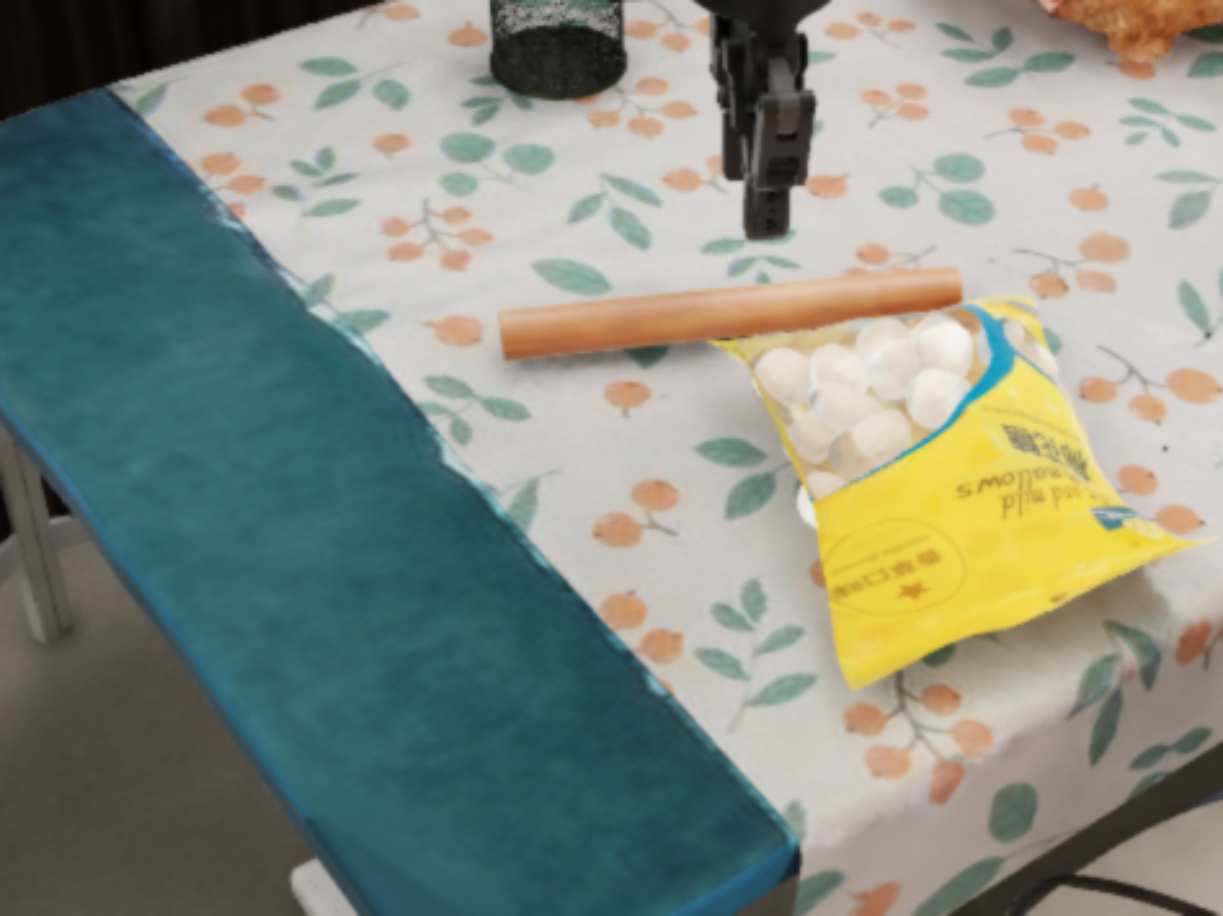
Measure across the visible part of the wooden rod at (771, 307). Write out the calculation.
Real span ≈ 24.1 cm
Opposite edges: (501, 336), (962, 287)
Span in pixels = sqrt((962 - 501)^2 + (336 - 287)^2) = 464 px
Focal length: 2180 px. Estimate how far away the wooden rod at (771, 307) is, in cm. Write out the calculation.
Depth = focal length * real span / span in pixels = 2180 * 24.1 / 464 = 113.2 cm
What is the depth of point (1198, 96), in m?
1.350
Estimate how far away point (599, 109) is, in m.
1.309
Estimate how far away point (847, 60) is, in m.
1.366
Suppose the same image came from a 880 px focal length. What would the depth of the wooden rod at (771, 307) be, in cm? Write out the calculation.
Depth = focal length * real span / span in pixels = 880 * 24.1 / 464 = 45.7 cm
